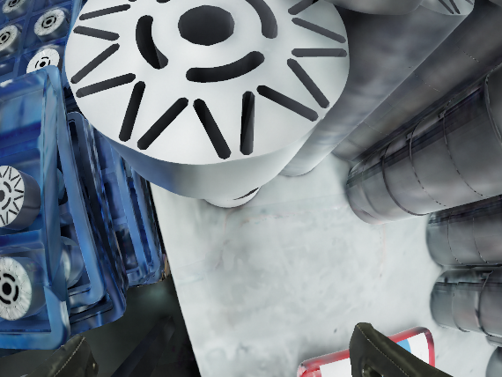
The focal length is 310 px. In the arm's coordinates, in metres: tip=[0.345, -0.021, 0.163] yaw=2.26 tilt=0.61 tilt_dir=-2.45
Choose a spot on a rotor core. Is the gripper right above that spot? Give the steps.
Rotor core: at (205, 21)
Going straight down, the gripper lands at: (217, 285)
Offset right in the image: about -0.001 m
Offset up in the image: about 0.094 m
Image right, in the arm's axes = (cos(yaw), sin(yaw)) = (cos(2.26), sin(2.26)) = (-0.636, 0.772)
Image up, in the arm's axes = (-sin(yaw), cos(yaw)) = (-0.772, -0.636)
Move = offset right * image right + offset up * image up = -0.001 * (-0.636, 0.772) + 0.094 * (-0.772, -0.636) = (-0.072, -0.061) m
Goal = tip + move = (0.345, -0.021) + (-0.072, -0.061) = (0.273, -0.082) m
Length of the move = sqrt((-0.072)^2 + (-0.061)^2) = 0.094 m
Lined up (within 0.02 m)? 0.094 >= 0.02, so no
